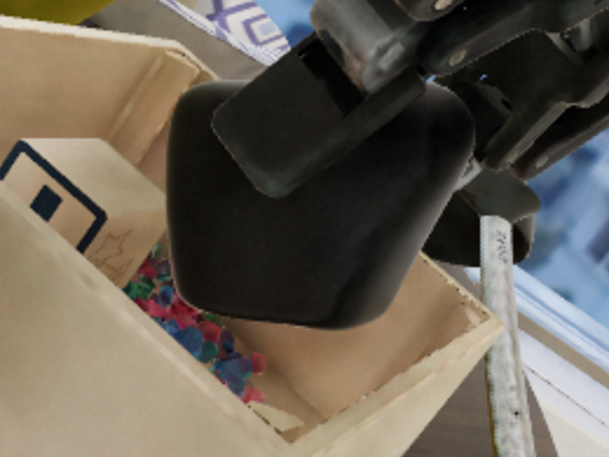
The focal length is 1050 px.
**nearer the camera? point <223, 455> or point <92, 228>**
point <223, 455>

**I want to know how far point <345, 308> is from point <556, 315>. Use inches. Round it.**
40

**Looking at this photo, what's the depth of point <153, 230>, in inches? Round it.**
11

